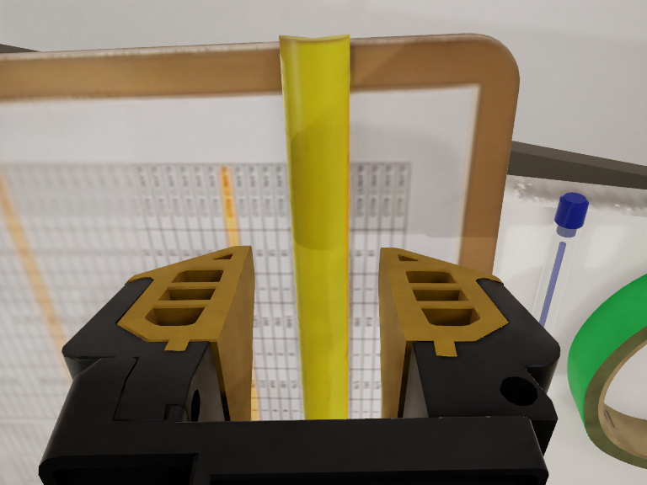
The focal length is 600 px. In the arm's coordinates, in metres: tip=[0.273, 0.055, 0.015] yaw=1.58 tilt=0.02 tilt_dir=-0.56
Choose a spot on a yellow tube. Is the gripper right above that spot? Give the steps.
Yellow tube: pixel (324, 122)
Where the gripper would land: (316, 246)
Gap right in the picture ≈ 0.001 m
Gap up in the picture ≈ 0.039 m
Picture right, in the arm's axes = (cos(yaw), sin(yaw)) = (cos(1.58), sin(1.58)) = (-0.009, 1.000)
Picture up, in the arm's axes = (-sin(yaw), cos(yaw)) = (-1.000, -0.009)
Move = gap right × picture right + gap up × picture up = 0.001 × (-0.009, 1.000) + 0.039 × (-1.000, -0.009) = (-0.039, 0.001) m
New position = tip + move = (0.273, 0.055) + (-0.039, 0.001) = (0.234, 0.056) m
Length of the move = √((-0.039)² + 0.001²) = 0.039 m
Lined up (within 0.02 m)? 0.039 ≥ 0.02, so no
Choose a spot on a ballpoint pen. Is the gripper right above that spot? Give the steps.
Ballpoint pen: pixel (554, 262)
Where the gripper would land: (316, 246)
Gap right in the picture ≈ 0.070 m
Gap up in the picture ≈ -0.006 m
Picture right, in the arm's axes = (cos(yaw), sin(yaw)) = (cos(1.58), sin(1.58)) = (-0.009, 1.000)
Picture up, in the arm's axes = (-sin(yaw), cos(yaw)) = (-1.000, -0.009)
Move = gap right × picture right + gap up × picture up = 0.070 × (-0.009, 1.000) + (-0.006) × (-1.000, -0.009) = (0.005, 0.070) m
New position = tip + move = (0.273, 0.055) + (0.005, 0.070) = (0.278, 0.125) m
Length of the move = √(0.005² + 0.070²) = 0.070 m
Lined up (within 0.02 m)? 0.070 ≥ 0.02, so no
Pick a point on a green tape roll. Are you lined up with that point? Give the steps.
Green tape roll: pixel (628, 311)
Where the gripper would land: (316, 246)
Gap right in the picture ≈ 0.096 m
Gap up in the picture ≈ -0.023 m
Picture right, in the arm's axes = (cos(yaw), sin(yaw)) = (cos(1.58), sin(1.58)) = (-0.009, 1.000)
Picture up, in the arm's axes = (-sin(yaw), cos(yaw)) = (-1.000, -0.009)
Move = gap right × picture right + gap up × picture up = 0.096 × (-0.009, 1.000) + (-0.023) × (-1.000, -0.009) = (0.022, 0.096) m
New position = tip + move = (0.273, 0.055) + (0.022, 0.096) = (0.295, 0.151) m
Length of the move = √(0.022² + 0.096²) = 0.098 m
Lined up (within 0.02 m)? 0.098 ≥ 0.02, so no
